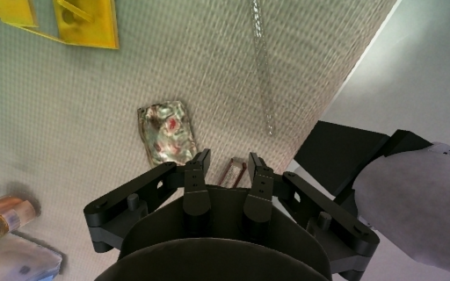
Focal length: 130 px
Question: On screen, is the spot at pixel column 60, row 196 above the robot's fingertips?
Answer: no

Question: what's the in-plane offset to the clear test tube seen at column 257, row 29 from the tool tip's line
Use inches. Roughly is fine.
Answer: 1 to the right, 6 up

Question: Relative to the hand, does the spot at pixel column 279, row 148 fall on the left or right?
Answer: right

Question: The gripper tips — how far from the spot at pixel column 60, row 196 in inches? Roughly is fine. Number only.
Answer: 17

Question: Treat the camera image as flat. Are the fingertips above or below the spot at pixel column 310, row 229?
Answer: above

